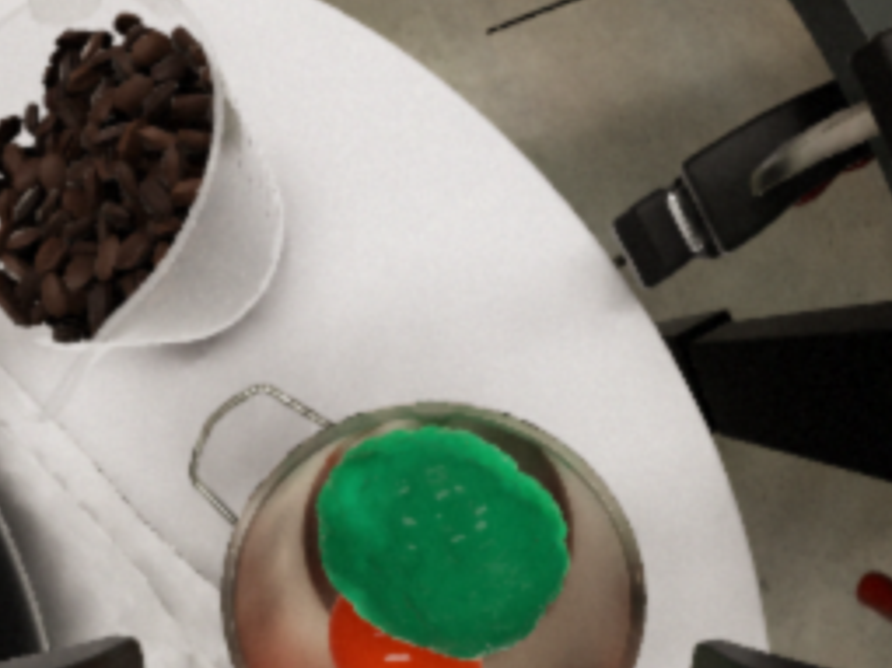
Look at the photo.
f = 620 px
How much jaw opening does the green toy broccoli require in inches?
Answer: 2.1 in
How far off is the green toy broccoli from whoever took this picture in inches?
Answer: 4.5 in
